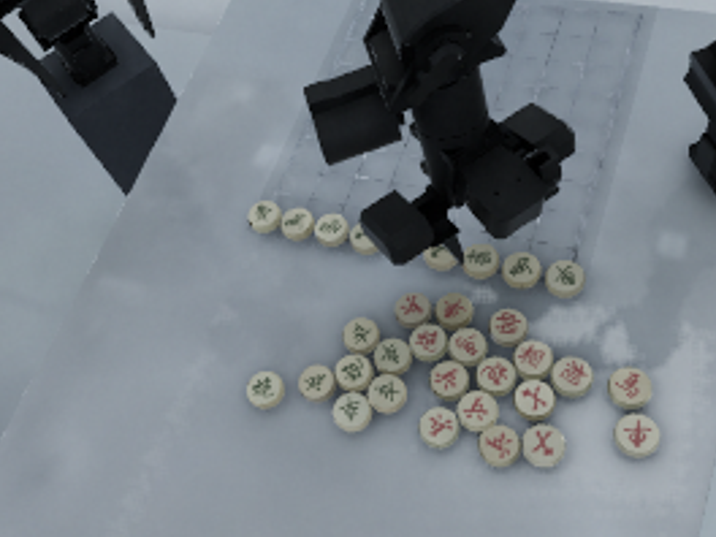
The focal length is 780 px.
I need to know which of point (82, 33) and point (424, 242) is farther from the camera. point (82, 33)
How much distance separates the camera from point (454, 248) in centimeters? approximately 68.9 centimeters
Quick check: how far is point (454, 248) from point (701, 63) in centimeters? approximately 25.1 centimeters
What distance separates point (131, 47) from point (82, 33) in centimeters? approximately 8.3 centimeters
